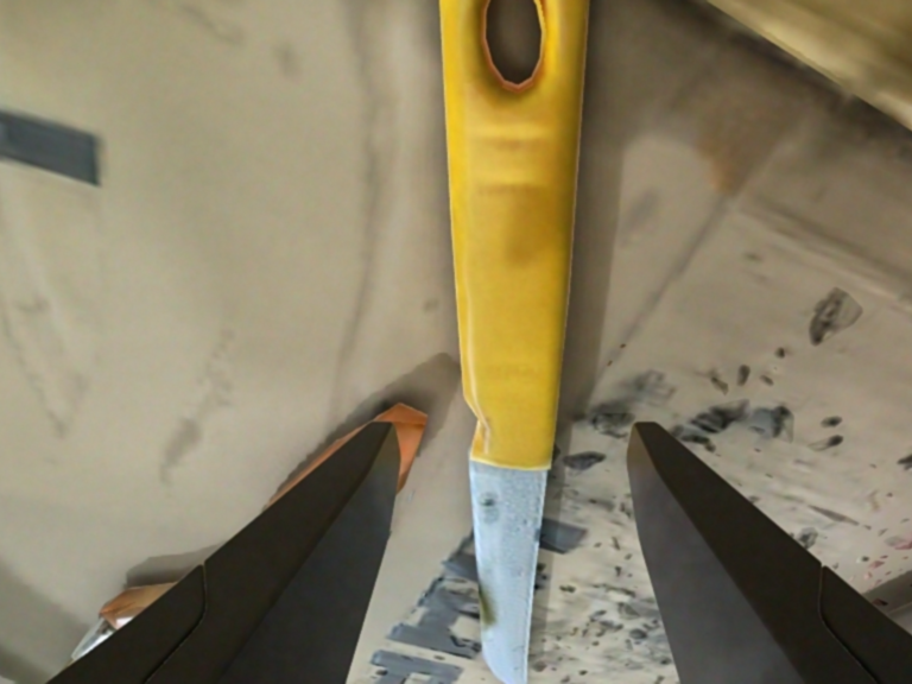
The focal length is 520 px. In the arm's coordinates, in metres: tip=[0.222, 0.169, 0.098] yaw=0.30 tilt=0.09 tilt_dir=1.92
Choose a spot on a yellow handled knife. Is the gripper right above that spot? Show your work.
Yellow handled knife: pixel (517, 379)
Spot straight below the gripper: (514, 357)
Error right in the image ≈ 0.000 m
Error up in the image ≈ -0.006 m
Image right, in the arm's axes = (cos(yaw), sin(yaw)) = (cos(0.30), sin(0.30)) = (0.955, 0.296)
Image up, in the arm's axes = (-sin(yaw), cos(yaw)) = (-0.296, 0.955)
Move = error right · image right + error up · image up = 0.000 · (0.955, 0.296) + (-0.006) · (-0.296, 0.955) = (0.002, -0.006) m
Goal = tip + move = (0.222, 0.169) + (0.002, -0.006) = (0.224, 0.163) m
Distance to move = √(0.002² + (-0.006)²) = 0.006 m
Lined up (within 0.02 m)? 0.006 < 0.02, so yes
